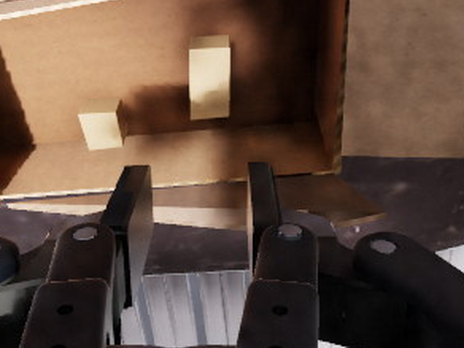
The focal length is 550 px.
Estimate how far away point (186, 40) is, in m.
0.25
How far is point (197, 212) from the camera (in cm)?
22.7
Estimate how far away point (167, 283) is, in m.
0.44
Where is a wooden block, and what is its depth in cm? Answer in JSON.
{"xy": [208, 102], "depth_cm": 25.0}
